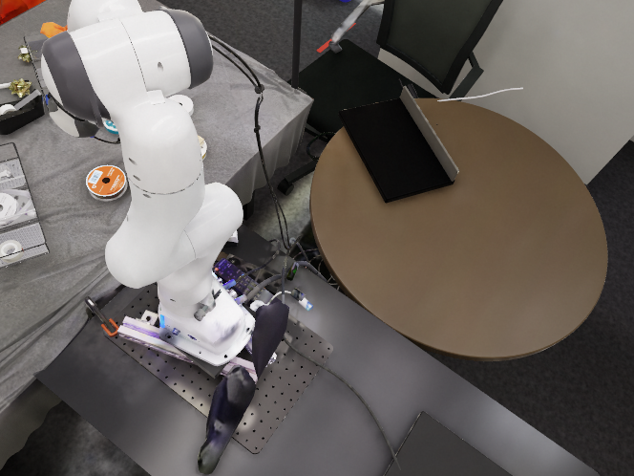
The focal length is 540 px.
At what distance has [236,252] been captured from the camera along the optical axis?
1421 mm

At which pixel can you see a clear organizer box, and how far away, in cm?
(18, 224), 137.2 cm

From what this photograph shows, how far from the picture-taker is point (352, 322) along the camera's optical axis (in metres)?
1.36

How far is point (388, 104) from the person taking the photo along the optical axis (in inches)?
69.56

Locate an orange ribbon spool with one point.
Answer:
(105, 187)

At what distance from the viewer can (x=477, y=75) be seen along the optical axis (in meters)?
2.05

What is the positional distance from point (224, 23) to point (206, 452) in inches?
95.41

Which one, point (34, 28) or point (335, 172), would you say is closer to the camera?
point (335, 172)

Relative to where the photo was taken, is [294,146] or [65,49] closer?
[65,49]

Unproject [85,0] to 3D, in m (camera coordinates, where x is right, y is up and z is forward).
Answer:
(-0.310, 0.318, 0.730)

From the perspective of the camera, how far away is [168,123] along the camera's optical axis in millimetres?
706

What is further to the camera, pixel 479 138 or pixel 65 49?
pixel 479 138

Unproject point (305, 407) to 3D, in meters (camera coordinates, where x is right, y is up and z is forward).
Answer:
(-0.027, -0.389, 1.242)

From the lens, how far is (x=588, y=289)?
1.53 m

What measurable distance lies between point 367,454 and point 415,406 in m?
0.16

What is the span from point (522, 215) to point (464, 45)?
0.80 m

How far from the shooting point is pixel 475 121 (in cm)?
181.5

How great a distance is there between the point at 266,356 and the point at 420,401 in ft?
1.27

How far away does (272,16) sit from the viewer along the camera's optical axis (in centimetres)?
301.0
